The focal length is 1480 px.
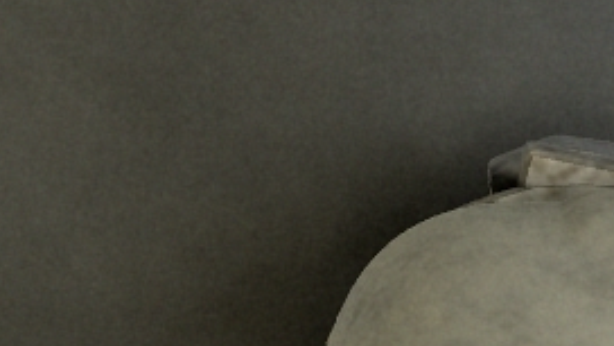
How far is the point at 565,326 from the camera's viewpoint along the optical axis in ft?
0.613

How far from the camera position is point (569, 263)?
193 millimetres

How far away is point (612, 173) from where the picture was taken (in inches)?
8.11

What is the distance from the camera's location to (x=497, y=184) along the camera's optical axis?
0.212 m

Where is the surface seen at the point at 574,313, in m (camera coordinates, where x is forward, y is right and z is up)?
(0.188, 0.034, -0.018)

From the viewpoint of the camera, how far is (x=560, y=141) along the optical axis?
21.5 cm

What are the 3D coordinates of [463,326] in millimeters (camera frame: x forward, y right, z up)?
(189, 20, -20)

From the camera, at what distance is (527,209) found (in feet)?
0.669

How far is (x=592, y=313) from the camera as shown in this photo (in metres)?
0.188

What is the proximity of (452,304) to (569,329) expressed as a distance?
0.051ft

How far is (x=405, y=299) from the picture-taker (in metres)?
0.195

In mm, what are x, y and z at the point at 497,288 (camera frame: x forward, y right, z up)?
(191, 25, -15)

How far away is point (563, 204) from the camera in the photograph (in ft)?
0.673
